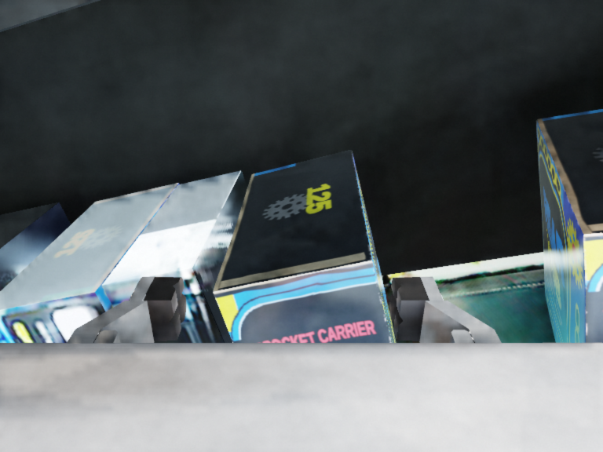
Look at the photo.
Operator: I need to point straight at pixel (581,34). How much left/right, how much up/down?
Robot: Right by 21.4 centimeters, up by 6.6 centimeters.
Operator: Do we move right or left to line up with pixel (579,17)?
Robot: Right.
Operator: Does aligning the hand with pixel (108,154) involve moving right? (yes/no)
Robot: No.
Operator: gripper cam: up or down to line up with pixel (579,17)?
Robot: Up.
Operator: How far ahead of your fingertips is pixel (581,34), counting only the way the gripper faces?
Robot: 23.7 centimeters.
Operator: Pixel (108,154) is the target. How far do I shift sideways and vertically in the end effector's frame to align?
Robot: Left by 17.6 centimeters, down by 4.5 centimeters.
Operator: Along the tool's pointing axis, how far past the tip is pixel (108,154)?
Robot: 28.4 centimeters.
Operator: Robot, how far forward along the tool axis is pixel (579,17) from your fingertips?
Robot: 23.7 centimeters.
